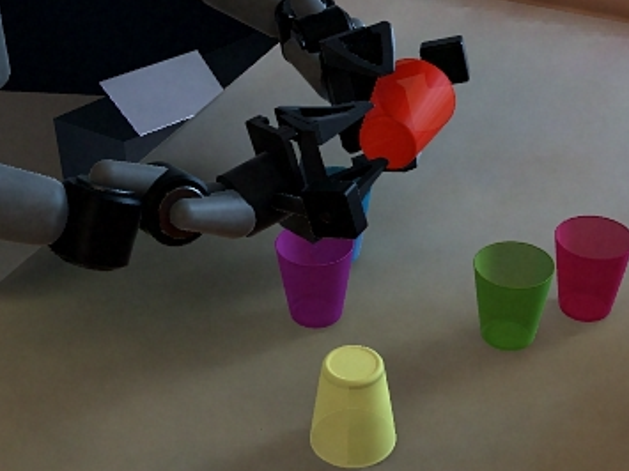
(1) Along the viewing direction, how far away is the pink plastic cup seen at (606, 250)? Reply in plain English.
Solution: The distance between the camera and the pink plastic cup seen at (606, 250) comes out to 123.1cm.
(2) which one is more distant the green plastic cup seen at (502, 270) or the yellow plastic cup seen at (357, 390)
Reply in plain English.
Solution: In this photo, of the green plastic cup seen at (502, 270) and the yellow plastic cup seen at (357, 390), the more distant one is the green plastic cup.
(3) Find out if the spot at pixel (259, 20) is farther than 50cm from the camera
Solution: yes
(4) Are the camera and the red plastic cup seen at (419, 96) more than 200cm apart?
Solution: no
